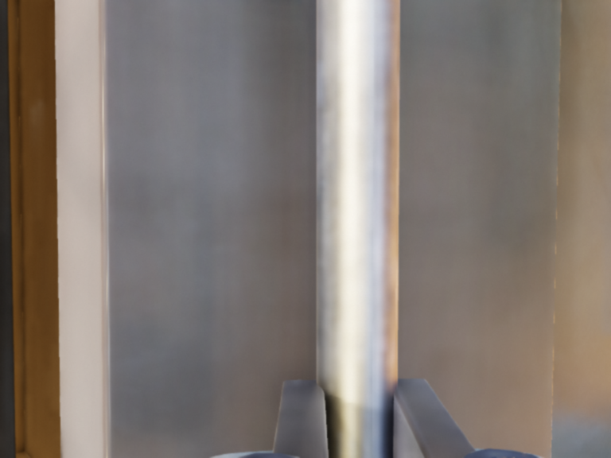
Question: How much farther away does the surface at (x=427, y=202) sit than the surface at (x=68, y=153) (inches)?
Answer: 1.9 inches

Question: distance camera the surface at (x=418, y=67)
I need it in inches.
Answer: 6.2 inches

Question: Between the surface at (x=604, y=76) and the surface at (x=104, y=141), which is further from where the shot was taken?
Answer: the surface at (x=604, y=76)

Question: What is the true 3D distance from the surface at (x=234, y=228) to the surface at (x=427, y=202) (inches)?
Answer: 2.5 inches

Question: please estimate depth for the surface at (x=234, y=228)
I need it in inches.
Answer: 4.7 inches

Question: How far from the camera would you say the surface at (x=209, y=309) is (inches)?
Answer: 4.6 inches

Question: How far apart, point to point, are the surface at (x=68, y=153) and the surface at (x=418, y=67) (inches)?
Answer: 3.6 inches

